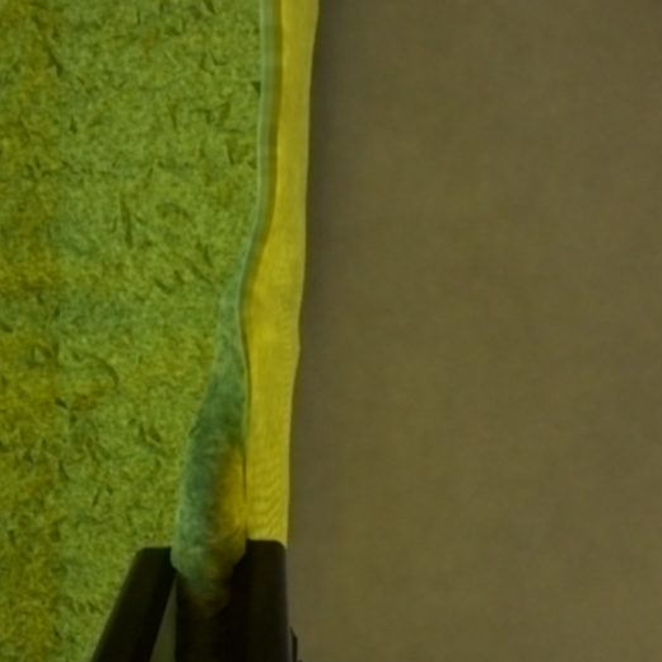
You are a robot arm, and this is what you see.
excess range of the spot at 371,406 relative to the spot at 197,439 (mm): 199
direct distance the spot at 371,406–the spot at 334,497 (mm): 35
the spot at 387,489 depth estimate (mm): 315
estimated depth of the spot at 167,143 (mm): 275
